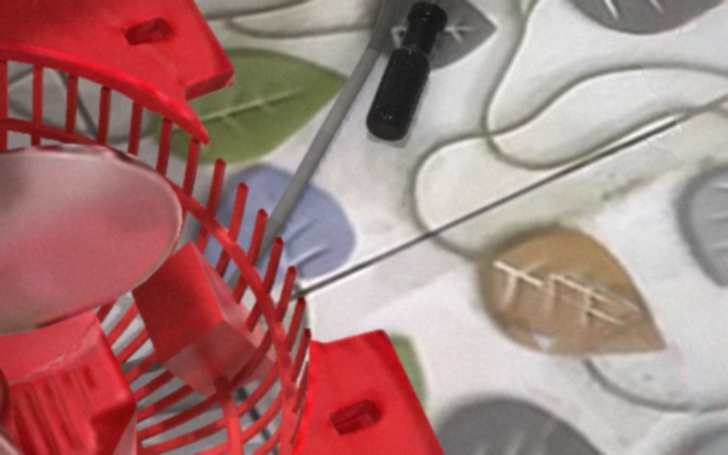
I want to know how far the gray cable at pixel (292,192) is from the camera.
93.3cm

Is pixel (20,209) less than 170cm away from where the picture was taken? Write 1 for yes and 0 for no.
1

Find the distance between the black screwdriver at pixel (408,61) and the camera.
94.9cm

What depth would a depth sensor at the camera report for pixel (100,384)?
84.8cm

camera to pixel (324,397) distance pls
80.4cm

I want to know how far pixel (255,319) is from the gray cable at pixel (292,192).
7.4cm

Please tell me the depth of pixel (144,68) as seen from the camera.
86.2cm

